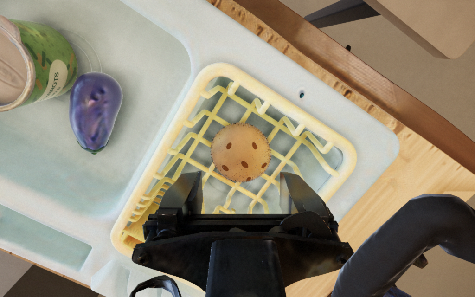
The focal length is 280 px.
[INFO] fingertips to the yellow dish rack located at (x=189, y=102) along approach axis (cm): 2.0
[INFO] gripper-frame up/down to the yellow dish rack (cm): up: 5.3
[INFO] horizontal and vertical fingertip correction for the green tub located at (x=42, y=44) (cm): left: 14.4 and up: 9.0
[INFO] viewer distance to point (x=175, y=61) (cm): 24.4
